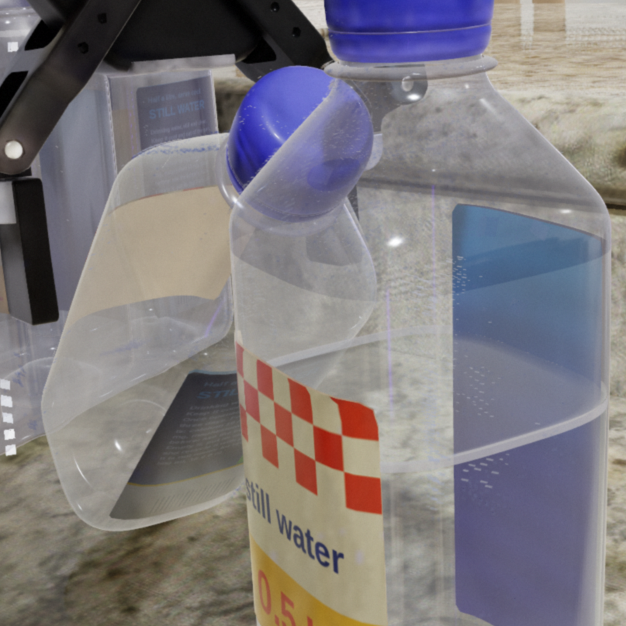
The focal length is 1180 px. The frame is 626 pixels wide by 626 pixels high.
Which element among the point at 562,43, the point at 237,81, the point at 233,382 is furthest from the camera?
the point at 562,43

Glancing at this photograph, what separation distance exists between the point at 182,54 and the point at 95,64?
0.03 metres

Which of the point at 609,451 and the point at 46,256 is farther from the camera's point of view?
the point at 609,451

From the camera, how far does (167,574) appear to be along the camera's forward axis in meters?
0.35

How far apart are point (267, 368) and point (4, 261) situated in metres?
0.12

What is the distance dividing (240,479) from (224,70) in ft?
0.90

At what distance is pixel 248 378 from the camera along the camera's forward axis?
23.0 cm

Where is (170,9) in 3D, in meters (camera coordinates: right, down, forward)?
(-0.037, -0.079, 0.305)

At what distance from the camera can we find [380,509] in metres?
0.20

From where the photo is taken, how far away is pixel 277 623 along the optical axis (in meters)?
0.24

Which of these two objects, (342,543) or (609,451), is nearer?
(342,543)

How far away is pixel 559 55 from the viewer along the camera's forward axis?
58.2 centimetres

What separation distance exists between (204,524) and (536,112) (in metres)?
0.20

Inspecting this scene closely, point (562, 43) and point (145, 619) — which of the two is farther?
point (562, 43)

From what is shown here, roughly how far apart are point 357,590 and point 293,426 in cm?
3.1

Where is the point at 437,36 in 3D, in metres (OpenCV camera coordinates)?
(0.022, -0.048, 0.203)

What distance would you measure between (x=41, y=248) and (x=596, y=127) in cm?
22.6

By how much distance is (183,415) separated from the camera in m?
0.30

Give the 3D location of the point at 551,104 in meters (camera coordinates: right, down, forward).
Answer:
(0.091, -0.079, 0.448)

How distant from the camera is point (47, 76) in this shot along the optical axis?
0.29 metres

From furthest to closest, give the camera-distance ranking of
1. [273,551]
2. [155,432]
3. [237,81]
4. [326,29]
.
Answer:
[326,29]
[237,81]
[155,432]
[273,551]

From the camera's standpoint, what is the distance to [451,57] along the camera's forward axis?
0.21 metres

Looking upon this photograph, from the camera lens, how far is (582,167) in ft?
1.44
